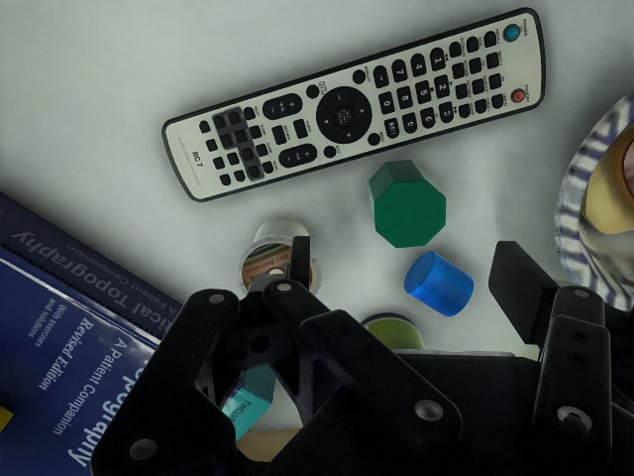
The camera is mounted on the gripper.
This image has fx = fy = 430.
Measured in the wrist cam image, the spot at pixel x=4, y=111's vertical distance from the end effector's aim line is 4.1 cm up.
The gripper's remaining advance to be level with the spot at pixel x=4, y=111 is 10.3 cm.
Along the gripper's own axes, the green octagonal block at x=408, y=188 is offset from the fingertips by 1.4 cm right, 0.8 cm up and 5.8 cm forward.
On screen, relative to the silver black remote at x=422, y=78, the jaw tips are lower.
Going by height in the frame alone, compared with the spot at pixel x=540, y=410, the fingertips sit higher.
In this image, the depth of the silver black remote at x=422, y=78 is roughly 22.1 cm.
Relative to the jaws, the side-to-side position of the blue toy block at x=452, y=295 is 4.9 cm right.
